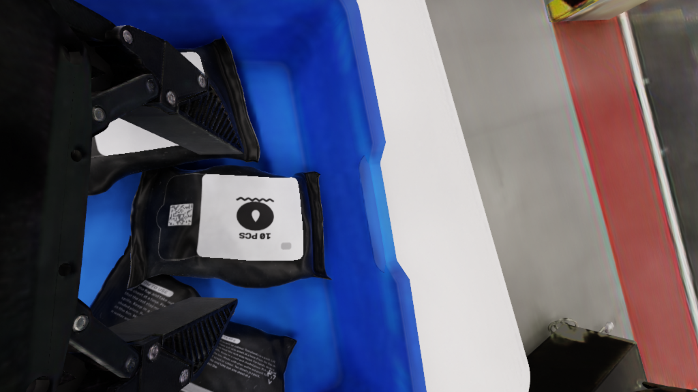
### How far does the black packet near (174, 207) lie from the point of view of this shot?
197 millimetres

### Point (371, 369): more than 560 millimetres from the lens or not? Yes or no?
No

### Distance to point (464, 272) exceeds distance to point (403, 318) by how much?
134 millimetres

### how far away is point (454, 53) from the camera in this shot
1467 millimetres

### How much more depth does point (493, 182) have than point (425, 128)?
1174 millimetres

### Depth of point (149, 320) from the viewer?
132 millimetres

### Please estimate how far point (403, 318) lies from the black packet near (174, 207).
157 millimetres

